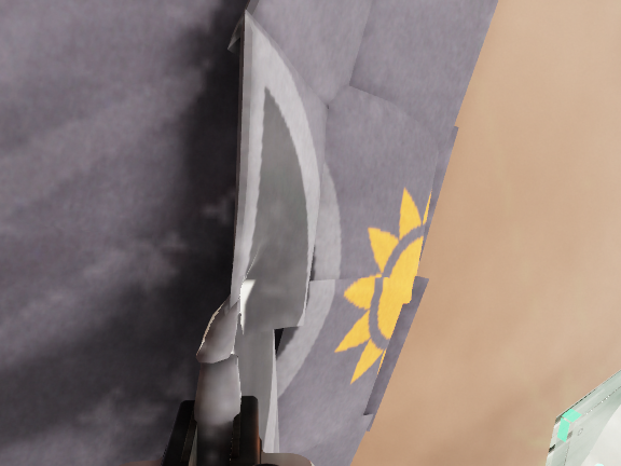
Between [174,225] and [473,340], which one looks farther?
[473,340]

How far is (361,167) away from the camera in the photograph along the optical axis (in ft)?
0.754

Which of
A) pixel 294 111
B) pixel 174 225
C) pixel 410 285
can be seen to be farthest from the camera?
pixel 410 285

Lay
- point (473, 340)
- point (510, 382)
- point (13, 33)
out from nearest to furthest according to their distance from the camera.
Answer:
1. point (13, 33)
2. point (473, 340)
3. point (510, 382)

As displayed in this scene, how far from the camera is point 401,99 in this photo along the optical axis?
9.55 inches

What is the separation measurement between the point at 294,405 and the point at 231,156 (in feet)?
0.358

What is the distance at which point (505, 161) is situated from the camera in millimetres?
335

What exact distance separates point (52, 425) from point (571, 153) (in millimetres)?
349

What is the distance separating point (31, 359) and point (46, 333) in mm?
11

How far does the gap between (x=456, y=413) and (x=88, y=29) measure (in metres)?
0.357

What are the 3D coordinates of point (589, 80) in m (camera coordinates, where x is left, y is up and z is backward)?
(-0.179, 0.098, -0.360)

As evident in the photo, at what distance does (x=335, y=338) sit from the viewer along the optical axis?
24.0 centimetres

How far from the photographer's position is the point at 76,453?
0.218m

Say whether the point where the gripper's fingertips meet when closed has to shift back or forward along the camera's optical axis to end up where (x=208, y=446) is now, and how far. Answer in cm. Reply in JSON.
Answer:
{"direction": "back", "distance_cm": 2.0}

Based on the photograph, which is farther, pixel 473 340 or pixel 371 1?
pixel 473 340

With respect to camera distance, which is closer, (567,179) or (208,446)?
(208,446)

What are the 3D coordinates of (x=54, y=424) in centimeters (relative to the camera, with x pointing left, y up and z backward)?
(9.8, -7.4, -20.8)

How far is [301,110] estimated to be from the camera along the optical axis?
0.629ft

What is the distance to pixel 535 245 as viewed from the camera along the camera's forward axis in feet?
1.286

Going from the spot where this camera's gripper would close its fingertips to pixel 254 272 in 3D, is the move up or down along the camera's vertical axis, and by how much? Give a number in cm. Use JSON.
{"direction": "up", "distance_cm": 4.4}

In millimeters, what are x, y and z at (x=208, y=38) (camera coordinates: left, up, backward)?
(36, 69, -193)

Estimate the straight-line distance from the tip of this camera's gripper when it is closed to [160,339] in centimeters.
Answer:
7.7

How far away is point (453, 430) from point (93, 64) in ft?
1.184

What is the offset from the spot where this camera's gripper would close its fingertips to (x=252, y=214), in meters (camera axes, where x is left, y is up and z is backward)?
(-0.009, 0.063, -0.010)

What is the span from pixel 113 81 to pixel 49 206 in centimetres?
4.7

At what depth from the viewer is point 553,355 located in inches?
18.71

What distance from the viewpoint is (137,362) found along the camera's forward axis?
0.221 m
